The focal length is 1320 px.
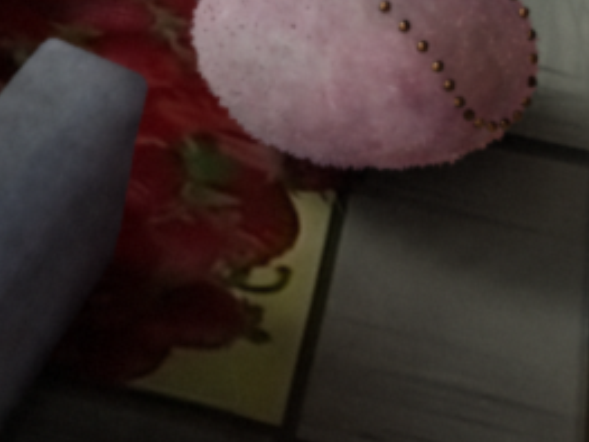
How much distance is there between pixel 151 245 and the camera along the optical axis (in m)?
0.265

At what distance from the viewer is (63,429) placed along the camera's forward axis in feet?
0.776

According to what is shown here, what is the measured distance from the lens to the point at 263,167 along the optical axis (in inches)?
11.11

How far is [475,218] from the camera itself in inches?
10.99

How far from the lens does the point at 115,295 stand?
25.6 centimetres

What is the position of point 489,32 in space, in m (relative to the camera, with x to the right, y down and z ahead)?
(0.037, -0.036, 0.248)

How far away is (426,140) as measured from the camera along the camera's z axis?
0.250 m

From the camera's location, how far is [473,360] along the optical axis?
256 millimetres

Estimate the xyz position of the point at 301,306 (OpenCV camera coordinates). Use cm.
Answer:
(0.1, 1.6, 26.0)

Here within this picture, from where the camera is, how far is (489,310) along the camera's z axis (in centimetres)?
26.4

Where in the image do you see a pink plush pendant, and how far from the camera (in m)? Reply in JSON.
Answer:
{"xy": [332, 19], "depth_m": 0.240}
